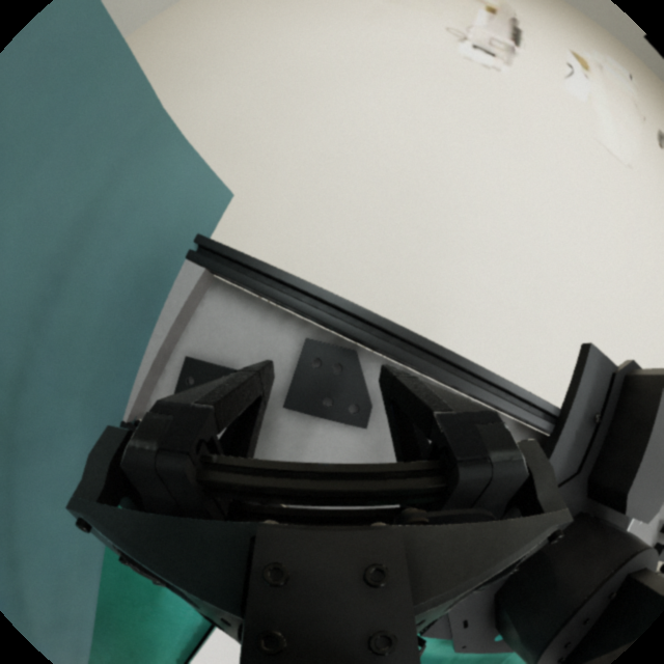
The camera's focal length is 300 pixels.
> Please estimate how far the bracket plate at (340, 392) lies ahead of the gripper tips along its pointing axis.
About 22 mm
> Please estimate how far the spot at pixel (374, 378) lies ahead of the gripper tips along its pointing axis.
About 31 mm
> Please estimate how far the spot at pixel (288, 390) lies ahead of the gripper tips along its pointing axis.
About 23 mm
> Please estimate how far the spot at pixel (513, 394) lies ahead of the gripper tips along its pointing axis.
About 9 mm
> What lateral correction lines the TCP up with the bracket plate at (340, 392)?
10 mm right
> What planar move lines the claw up with the spot at pixel (288, 390), no forward motion?
24 mm left, 32 mm down
> Relative to the hand, does the spot at pixel (513, 394) fall on the left or right?
Right
